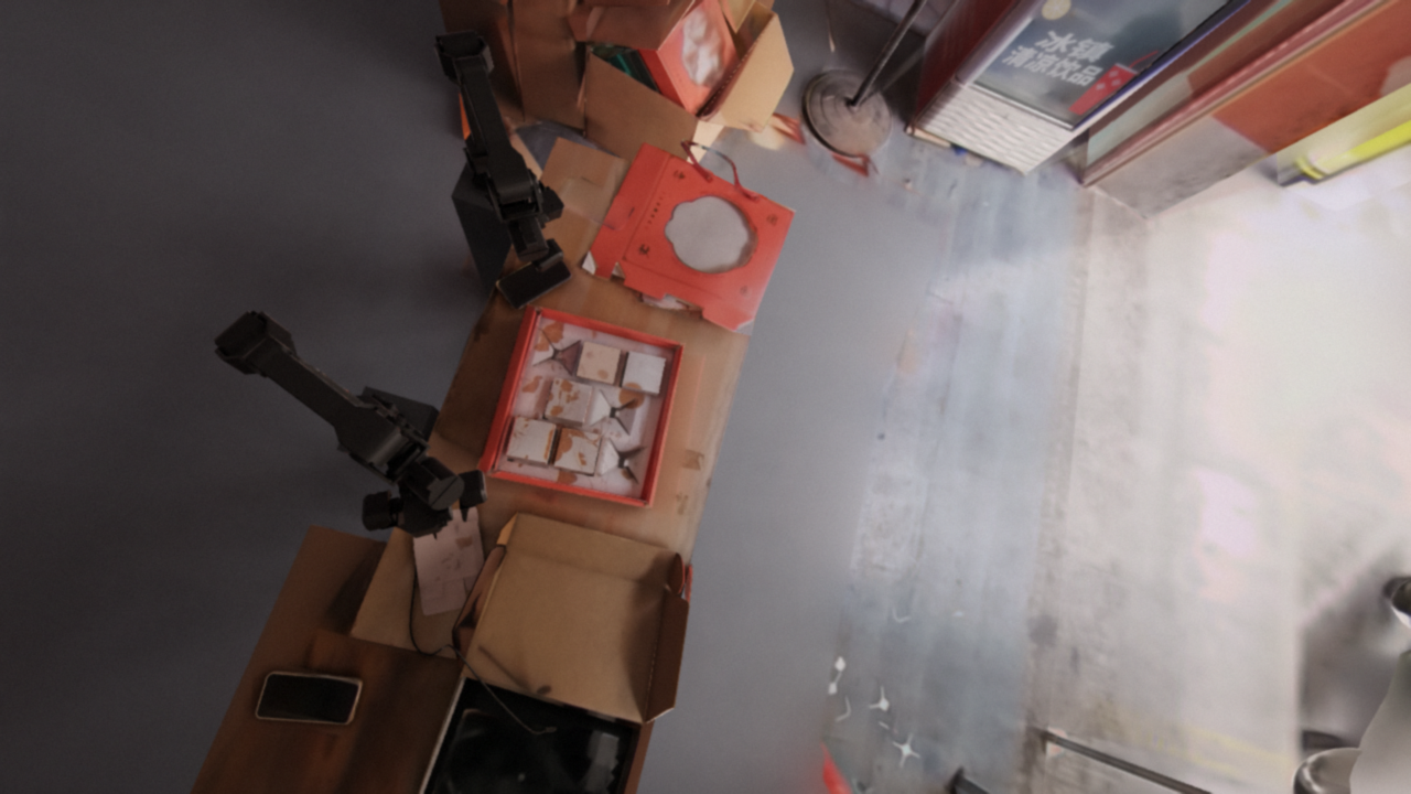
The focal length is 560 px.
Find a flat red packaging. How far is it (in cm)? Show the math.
Position in the image: (656, 213)
Opposite edges: (611, 206), (772, 271)
Size in the image = sqrt((772 - 611)^2 + (271 - 206)^2) = 174 px
Physical size ≈ 43.1 cm
Depth = focal length * physical size / size in the image = 560 * 43.1 / 174 = 138.7 cm
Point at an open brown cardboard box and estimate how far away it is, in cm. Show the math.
Position in the image: (551, 640)
Opposite edges: (471, 590), (677, 688)
Size in the image = sqrt((677 - 471)^2 + (688 - 590)^2) = 228 px
Physical size ≈ 44.0 cm
Depth = focal length * physical size / size in the image = 560 * 44.0 / 228 = 108.1 cm
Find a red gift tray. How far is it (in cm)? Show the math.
Position in the image: (631, 430)
Opposite edges: (563, 491), (602, 322)
Size in the image = sqrt((602 - 563)^2 + (491 - 322)^2) = 173 px
Physical size ≈ 38.3 cm
Depth = focal length * physical size / size in the image = 560 * 38.3 / 173 = 124.0 cm
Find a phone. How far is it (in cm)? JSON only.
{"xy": [290, 690], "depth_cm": 102.9}
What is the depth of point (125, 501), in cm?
161.8
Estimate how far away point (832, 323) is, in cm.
228.8
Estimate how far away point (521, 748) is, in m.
1.057
